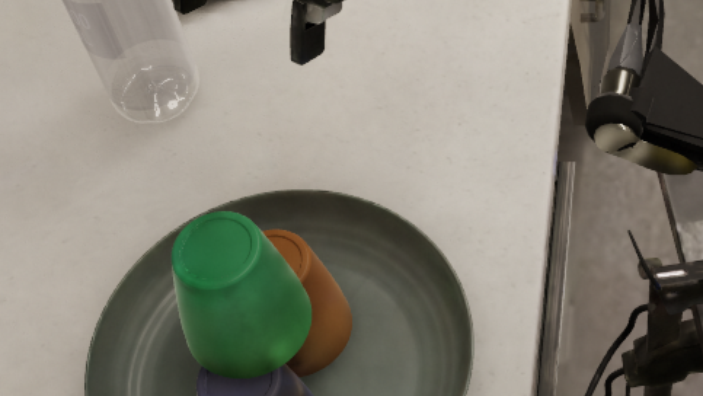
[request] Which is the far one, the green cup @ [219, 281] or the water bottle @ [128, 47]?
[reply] Probably the water bottle.
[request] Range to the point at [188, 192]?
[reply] Somewhere near 92 cm.
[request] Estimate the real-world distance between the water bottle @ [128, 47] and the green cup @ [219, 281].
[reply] 28 cm or so.
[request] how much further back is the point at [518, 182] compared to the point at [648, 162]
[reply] 43 cm more distance.
